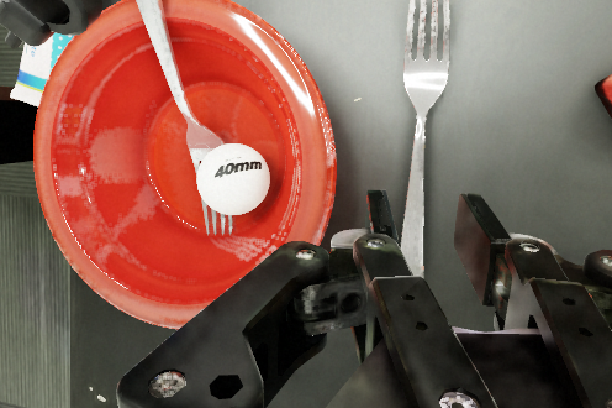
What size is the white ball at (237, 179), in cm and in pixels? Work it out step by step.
True size ≈ 3.9 cm
Edges: (197, 179), (270, 179)
Apparent size = 270 − 197 = 73 px
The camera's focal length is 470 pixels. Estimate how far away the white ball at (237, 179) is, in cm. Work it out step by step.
Depth = focal length × true size ÷ apparent size = 470 × 3.9 ÷ 73 = 25.1 cm
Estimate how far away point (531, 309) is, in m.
0.101
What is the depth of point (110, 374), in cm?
33.5
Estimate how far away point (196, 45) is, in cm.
25.3
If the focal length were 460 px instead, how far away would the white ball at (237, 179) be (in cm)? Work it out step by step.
Depth = focal length × true size ÷ apparent size = 460 × 3.9 ÷ 73 = 24.6 cm
